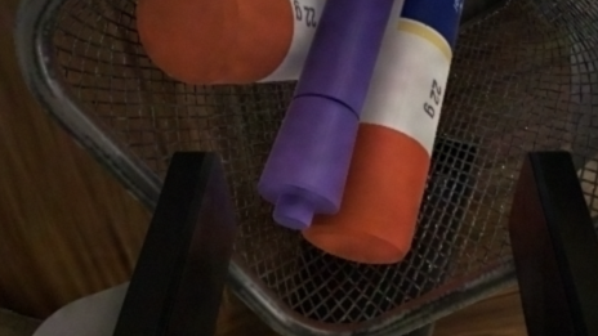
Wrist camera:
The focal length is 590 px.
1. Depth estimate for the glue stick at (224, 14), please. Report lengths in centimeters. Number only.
11.1
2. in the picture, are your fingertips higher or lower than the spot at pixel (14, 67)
lower
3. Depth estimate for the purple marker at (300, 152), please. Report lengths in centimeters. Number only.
11.9
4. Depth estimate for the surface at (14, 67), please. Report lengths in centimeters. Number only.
21.7
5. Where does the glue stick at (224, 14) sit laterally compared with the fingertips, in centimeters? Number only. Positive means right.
-2.8
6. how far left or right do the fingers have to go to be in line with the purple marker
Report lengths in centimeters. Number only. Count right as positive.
-1.5
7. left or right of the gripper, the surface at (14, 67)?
left
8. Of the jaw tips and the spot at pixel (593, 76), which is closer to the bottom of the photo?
the jaw tips
